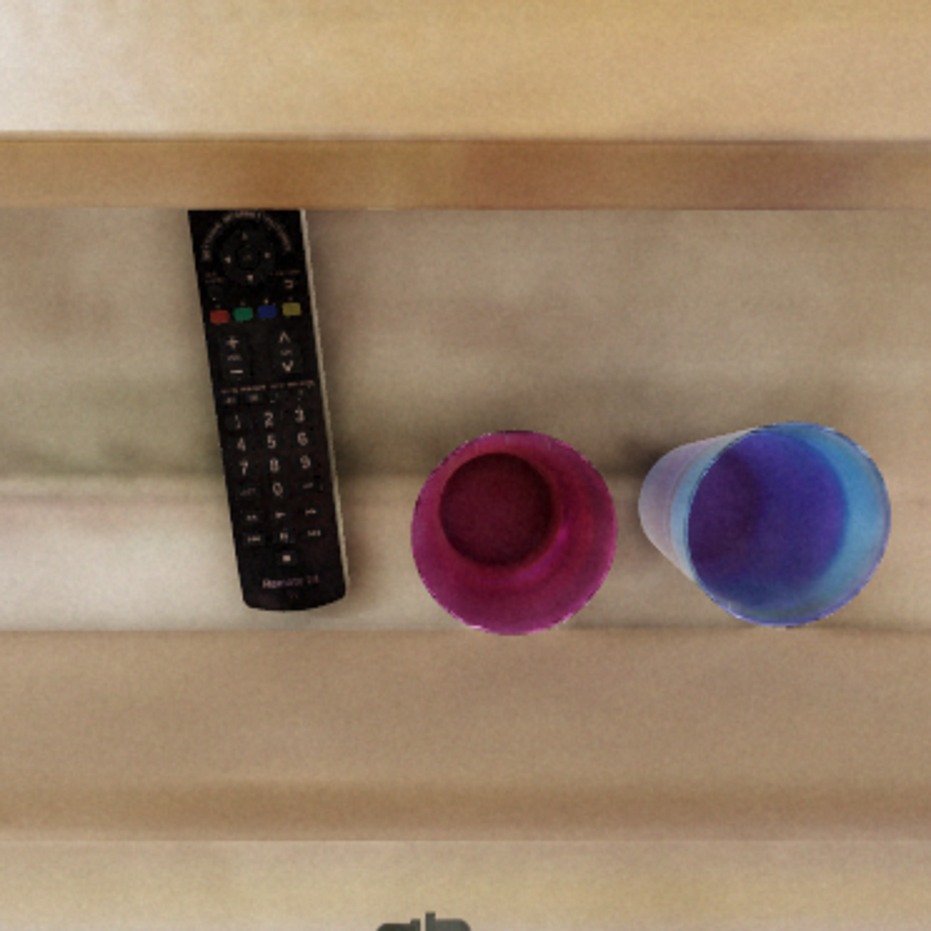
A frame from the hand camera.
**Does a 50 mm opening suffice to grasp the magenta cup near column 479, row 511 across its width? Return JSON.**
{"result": false}

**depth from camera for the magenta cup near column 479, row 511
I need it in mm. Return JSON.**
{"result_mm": 301}

